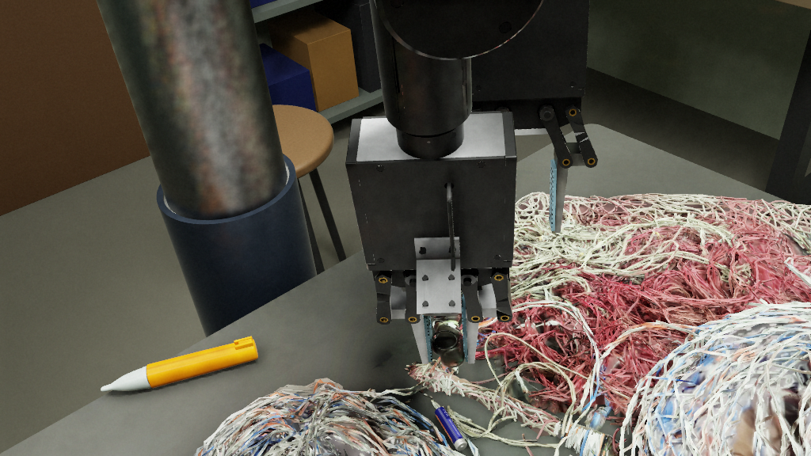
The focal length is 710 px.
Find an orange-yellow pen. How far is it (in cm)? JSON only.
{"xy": [206, 361], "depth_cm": 69.5}
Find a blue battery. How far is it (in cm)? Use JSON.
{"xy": [439, 414], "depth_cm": 63.5}
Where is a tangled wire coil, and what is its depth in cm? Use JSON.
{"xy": [333, 424], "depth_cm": 60.1}
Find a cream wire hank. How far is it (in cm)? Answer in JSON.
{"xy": [590, 224], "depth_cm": 79.0}
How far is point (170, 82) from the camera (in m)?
0.654
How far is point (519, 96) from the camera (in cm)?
55.5
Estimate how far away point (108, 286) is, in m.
1.975
